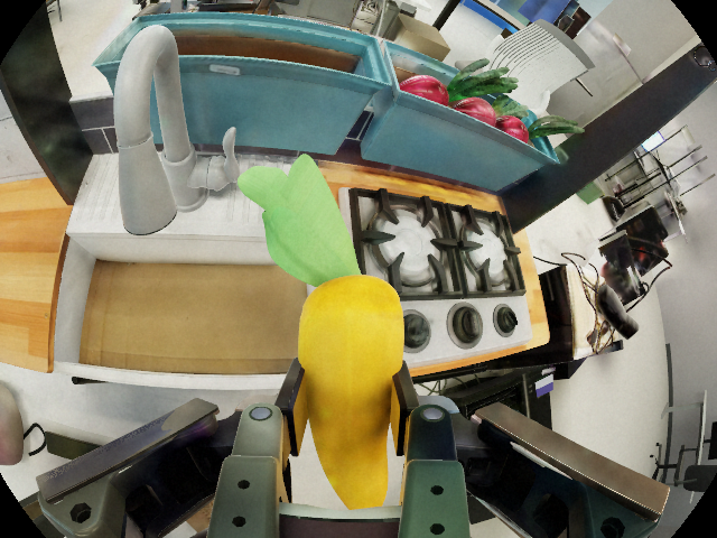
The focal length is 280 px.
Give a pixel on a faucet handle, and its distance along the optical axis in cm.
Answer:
(216, 179), 24.1 cm

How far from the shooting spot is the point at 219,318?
1.082ft

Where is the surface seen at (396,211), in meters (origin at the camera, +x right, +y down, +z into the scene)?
(0.048, -0.073, 0.355)

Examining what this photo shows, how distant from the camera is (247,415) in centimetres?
6.7

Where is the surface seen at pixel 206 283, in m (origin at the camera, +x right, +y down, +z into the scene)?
(-0.204, 0.019, 0.345)

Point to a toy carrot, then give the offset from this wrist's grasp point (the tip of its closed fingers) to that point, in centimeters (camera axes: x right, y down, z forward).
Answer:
[347, 369], offset (0.0, -1.4, -2.3)

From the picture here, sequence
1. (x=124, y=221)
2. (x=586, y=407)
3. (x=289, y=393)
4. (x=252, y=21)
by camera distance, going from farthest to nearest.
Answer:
1. (x=586, y=407)
2. (x=252, y=21)
3. (x=124, y=221)
4. (x=289, y=393)

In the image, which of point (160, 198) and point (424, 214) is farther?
point (424, 214)

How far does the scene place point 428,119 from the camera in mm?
251

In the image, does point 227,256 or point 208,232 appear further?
point 227,256

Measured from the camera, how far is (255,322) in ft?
1.139

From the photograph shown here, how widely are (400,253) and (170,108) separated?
0.871ft

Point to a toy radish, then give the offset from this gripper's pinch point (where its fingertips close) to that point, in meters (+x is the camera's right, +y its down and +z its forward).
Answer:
(419, 87), offset (0.064, -0.225, 0.119)

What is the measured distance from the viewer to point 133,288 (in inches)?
11.95

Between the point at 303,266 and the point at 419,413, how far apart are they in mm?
70

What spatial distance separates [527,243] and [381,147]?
348mm

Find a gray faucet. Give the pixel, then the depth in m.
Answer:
[150,53], 0.082 m

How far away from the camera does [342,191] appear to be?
1.122ft

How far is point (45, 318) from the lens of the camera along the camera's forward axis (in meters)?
0.169

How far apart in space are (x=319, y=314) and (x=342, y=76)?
7.68 inches

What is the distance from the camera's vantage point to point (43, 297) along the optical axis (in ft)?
0.568
